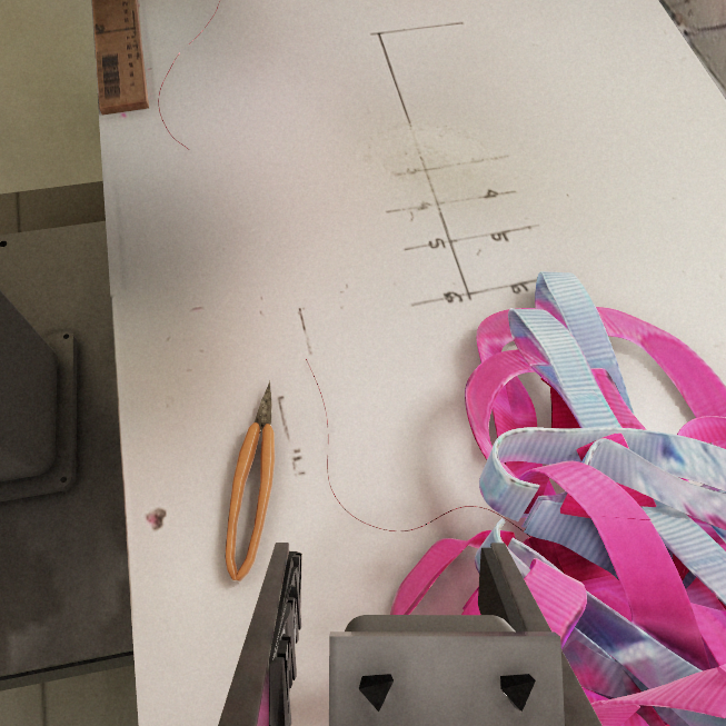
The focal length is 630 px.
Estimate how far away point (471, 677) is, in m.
0.073
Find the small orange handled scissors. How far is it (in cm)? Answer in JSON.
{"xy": [268, 446], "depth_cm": 32.8}
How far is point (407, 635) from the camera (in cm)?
7.5
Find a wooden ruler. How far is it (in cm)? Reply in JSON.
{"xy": [130, 96], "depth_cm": 44.7}
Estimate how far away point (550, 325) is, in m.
0.322
